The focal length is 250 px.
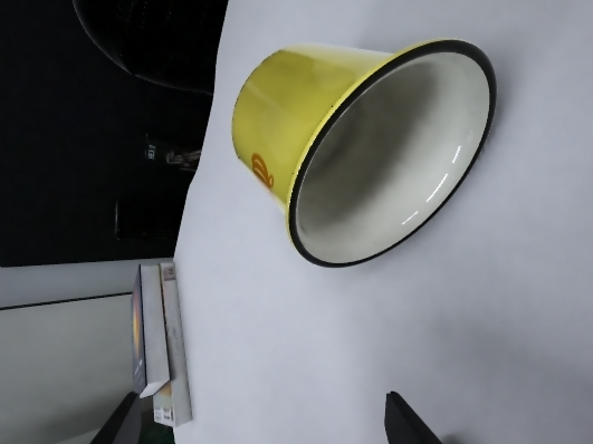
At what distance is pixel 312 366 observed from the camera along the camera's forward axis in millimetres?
220

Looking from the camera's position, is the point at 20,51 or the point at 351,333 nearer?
the point at 351,333

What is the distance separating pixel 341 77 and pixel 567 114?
90 millimetres

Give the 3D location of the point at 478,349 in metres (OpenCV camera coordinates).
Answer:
(0.078, 0.056, 0.140)

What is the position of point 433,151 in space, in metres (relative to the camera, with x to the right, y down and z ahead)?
(0.063, -0.037, 0.139)

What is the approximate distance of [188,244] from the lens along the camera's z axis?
1.560ft

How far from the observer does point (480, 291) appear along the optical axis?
13.8 cm

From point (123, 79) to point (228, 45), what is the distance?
1.300 ft

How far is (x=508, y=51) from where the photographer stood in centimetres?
12.6

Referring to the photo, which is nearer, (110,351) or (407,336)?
(407,336)

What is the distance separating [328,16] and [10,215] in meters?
0.944

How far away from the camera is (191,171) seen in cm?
79.5

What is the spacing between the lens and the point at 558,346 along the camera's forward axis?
0.122 meters

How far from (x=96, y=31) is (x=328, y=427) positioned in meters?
0.592

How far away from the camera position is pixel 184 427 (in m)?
0.478

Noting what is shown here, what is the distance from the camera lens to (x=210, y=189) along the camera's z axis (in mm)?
387
